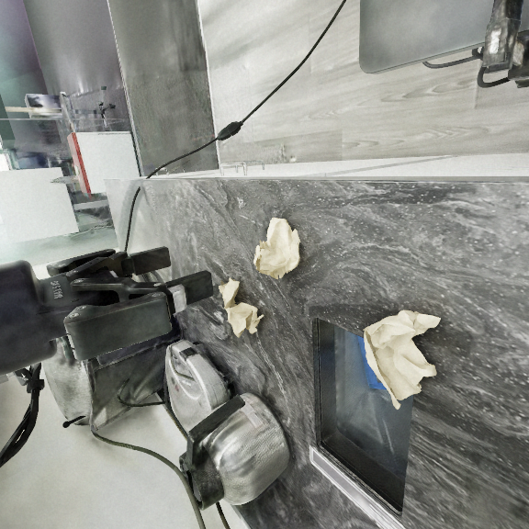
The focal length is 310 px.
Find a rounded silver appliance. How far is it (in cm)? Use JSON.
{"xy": [261, 452], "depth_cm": 53.0}
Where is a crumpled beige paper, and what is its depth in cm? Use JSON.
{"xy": [267, 259], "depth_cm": 39.8}
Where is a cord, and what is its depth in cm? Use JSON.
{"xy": [186, 487], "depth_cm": 49.7}
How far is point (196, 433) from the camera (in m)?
0.49
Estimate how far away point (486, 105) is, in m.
0.91
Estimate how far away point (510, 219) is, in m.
0.23
